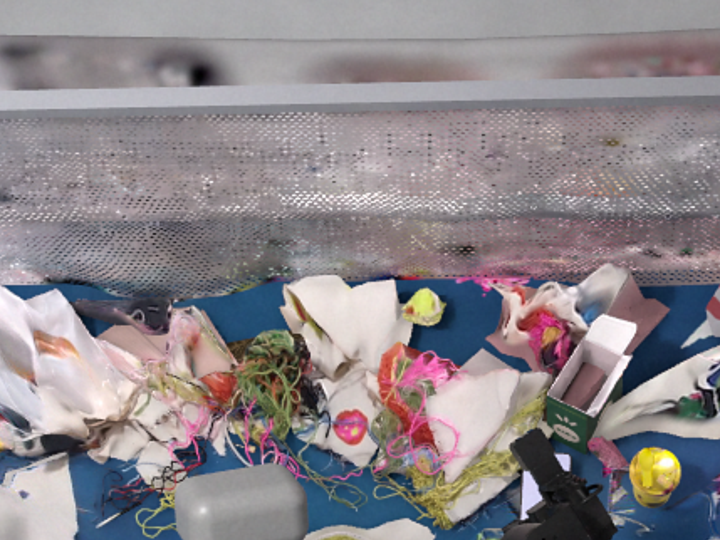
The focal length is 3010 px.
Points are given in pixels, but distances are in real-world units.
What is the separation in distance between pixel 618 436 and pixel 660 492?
0.464ft

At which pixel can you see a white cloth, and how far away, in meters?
(37, 524), 4.493 meters

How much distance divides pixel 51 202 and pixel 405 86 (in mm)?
647

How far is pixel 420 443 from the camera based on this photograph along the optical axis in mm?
4476

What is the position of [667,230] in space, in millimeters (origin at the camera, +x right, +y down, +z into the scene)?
(454, -58, 4452)

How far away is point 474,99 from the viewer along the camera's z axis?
4053 millimetres

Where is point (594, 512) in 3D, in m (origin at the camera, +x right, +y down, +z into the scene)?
(0.312, 0.323, 4.006)

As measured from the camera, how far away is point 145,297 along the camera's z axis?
15.240ft

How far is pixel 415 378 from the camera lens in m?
4.493

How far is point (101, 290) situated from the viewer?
4.660m

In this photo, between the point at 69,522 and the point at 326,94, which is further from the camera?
the point at 69,522

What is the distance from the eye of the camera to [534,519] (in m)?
4.116

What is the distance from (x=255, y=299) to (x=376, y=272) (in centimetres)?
19.2

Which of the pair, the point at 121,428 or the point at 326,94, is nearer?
the point at 326,94

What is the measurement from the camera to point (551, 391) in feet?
14.515

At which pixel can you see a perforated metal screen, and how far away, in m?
(140, 104), 4.064 m

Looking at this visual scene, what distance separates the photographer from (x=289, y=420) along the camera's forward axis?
14.800 feet

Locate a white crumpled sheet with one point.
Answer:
[26, 342]

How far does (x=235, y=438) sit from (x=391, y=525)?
277 millimetres
